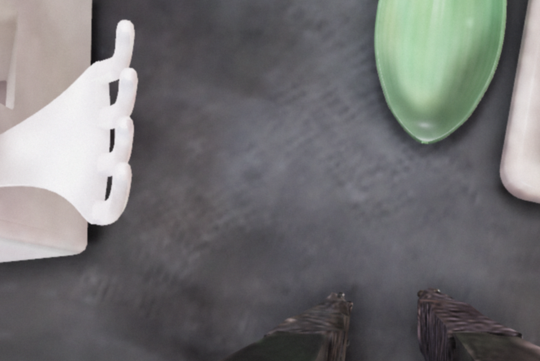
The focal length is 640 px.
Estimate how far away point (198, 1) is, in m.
0.180
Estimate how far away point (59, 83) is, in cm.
15.0
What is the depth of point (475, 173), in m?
0.166
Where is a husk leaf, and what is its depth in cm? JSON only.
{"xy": [429, 65], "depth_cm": 17.1}
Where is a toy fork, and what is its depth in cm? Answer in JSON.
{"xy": [57, 140], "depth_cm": 9.6}
